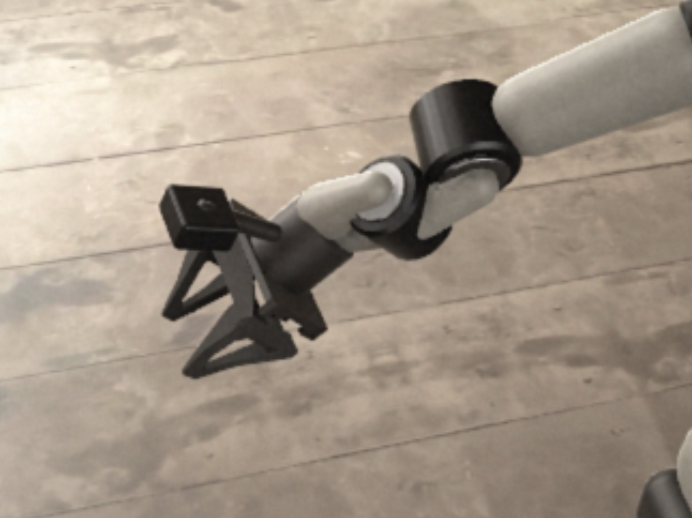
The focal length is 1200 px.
How far back from the lens is the spot at pixel <223, 48>?
a: 65.3 in
b: 31.8 in
c: 134.1 in
a
Check whether the distance from the camera to the spot at pixel <583, 508> is below 76 in.
a: No
b: Yes
b
Depth reading at the spot at pixel <264, 31>?
a: 19.1 in
b: 35.8 in
c: 66.9 in
c
What depth does the camera see the spot at pixel <20, 22> at?
a: 261.6 in
b: 131.4 in
c: 520.8 in
d: 66.0 in
d
depth check: the spot at pixel <211, 371> vs the spot at pixel <78, 414>, which is farther
a: the spot at pixel <78, 414>
b: the spot at pixel <211, 371>
a
Determine the distance from the spot at pixel <20, 22> to the spot at pixel <264, 31>.
a: 13.5 in
b: 7.6 in
a
What depth would a depth sensor at the camera report for the spot at pixel <440, 476>?
a: 9.9 in
b: 20.8 in
c: 92.8 in
d: 44.0 in
d
